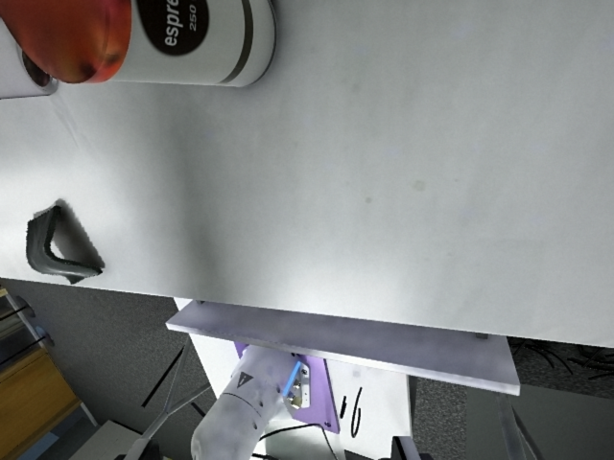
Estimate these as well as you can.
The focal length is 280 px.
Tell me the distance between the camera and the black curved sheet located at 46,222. 427mm
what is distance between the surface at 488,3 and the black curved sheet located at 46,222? 587mm
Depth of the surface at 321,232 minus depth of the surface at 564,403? -939mm
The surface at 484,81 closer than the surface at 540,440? yes
